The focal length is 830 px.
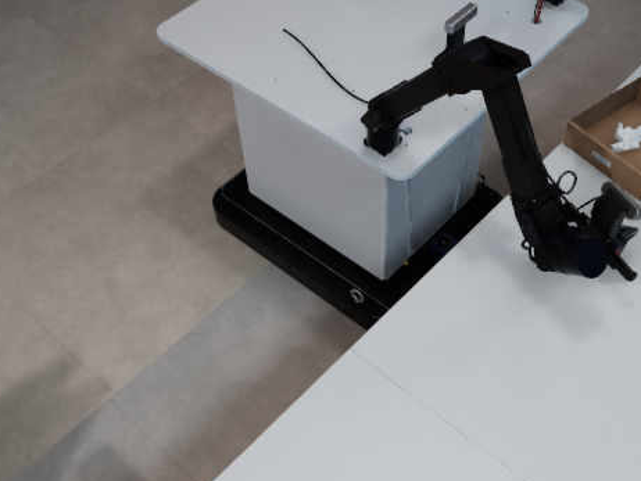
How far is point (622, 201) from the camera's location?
1.264 metres

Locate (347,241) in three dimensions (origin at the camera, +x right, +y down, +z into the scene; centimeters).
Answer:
(6.9, 0.3, 211.5)

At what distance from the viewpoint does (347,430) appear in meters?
1.218

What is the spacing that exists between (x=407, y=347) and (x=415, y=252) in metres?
0.918

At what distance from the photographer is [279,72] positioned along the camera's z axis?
1738 millimetres

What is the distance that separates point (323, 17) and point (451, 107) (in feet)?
1.324

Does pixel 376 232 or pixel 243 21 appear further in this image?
pixel 376 232

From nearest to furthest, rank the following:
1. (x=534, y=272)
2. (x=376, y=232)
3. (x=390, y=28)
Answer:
(x=534, y=272), (x=390, y=28), (x=376, y=232)

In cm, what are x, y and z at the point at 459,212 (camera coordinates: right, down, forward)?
(38.0, -7.6, 224.8)

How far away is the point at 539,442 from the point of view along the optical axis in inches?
46.90

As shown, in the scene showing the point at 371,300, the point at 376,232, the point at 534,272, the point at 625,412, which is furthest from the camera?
the point at 371,300

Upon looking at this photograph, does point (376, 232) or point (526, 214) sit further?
point (376, 232)

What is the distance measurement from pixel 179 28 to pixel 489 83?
0.927 m

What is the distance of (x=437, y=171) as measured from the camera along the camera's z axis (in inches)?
79.32

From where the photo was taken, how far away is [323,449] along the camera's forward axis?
120.1 centimetres

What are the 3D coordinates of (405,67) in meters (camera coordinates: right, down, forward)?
(0.179, -0.364, 1.731)

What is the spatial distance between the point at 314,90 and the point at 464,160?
0.562 m

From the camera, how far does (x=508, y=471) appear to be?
45.91 inches

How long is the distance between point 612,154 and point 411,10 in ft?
2.038

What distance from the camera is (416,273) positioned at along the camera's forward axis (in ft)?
7.086

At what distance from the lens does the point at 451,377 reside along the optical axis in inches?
49.80

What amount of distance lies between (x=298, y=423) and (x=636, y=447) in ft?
1.595
